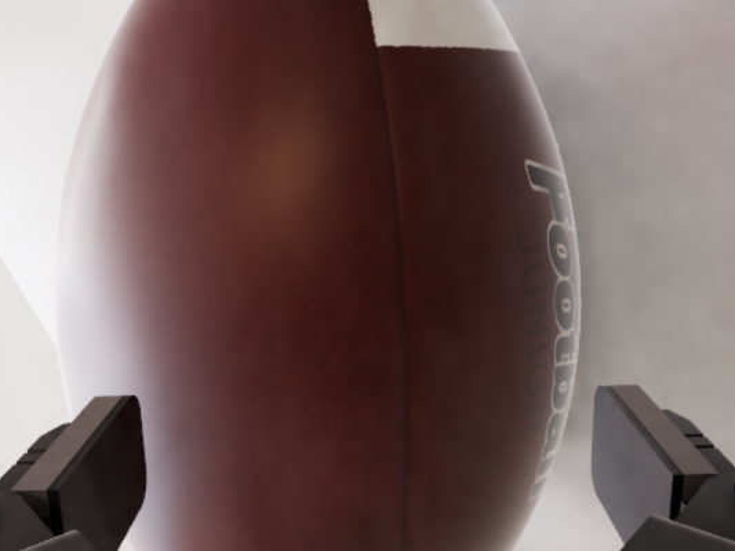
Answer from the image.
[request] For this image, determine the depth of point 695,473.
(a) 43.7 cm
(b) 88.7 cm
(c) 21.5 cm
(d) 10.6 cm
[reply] d
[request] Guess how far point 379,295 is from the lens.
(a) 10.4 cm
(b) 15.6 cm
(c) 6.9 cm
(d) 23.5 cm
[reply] b
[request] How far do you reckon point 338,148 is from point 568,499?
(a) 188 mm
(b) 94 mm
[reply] a
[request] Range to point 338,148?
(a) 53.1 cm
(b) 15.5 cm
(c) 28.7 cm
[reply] b
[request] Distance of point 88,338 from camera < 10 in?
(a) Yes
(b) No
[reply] a
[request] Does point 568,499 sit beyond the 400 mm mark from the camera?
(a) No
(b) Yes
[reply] a
